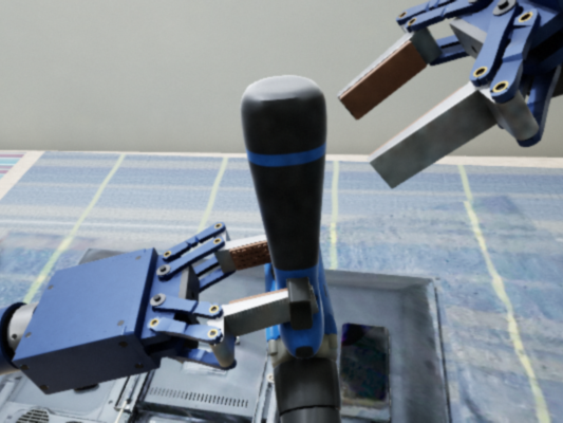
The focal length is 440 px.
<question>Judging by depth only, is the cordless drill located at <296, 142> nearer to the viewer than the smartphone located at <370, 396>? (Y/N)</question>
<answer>Y.</answer>
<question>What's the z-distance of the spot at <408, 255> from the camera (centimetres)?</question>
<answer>93.3 cm.</answer>
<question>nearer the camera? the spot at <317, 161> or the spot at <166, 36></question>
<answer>The spot at <317, 161>.</answer>
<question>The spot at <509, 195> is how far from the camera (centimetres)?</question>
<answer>105.6 cm.</answer>
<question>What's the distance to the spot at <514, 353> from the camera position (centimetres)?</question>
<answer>75.5 cm.</answer>
